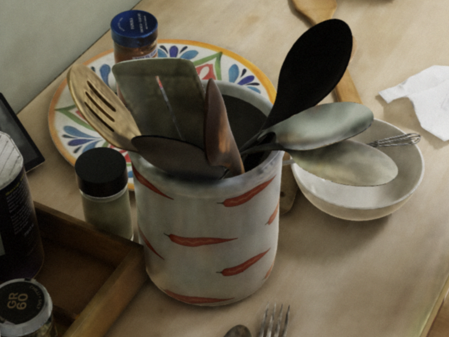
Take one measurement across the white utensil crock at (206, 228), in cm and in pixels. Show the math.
True size ≈ 13.3 cm
Edges: (138, 228), (278, 228)
Apparent size = 278 − 138 = 140 px
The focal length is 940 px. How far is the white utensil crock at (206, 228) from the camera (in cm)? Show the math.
Depth = focal length × true size ÷ apparent size = 940 × 13.3 ÷ 140 = 89.3 cm
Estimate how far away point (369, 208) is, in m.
0.957
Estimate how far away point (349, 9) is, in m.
1.297
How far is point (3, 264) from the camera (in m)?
0.874
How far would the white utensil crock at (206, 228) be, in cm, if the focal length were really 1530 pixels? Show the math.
Depth = focal length × true size ÷ apparent size = 1530 × 13.3 ÷ 140 = 145.3 cm
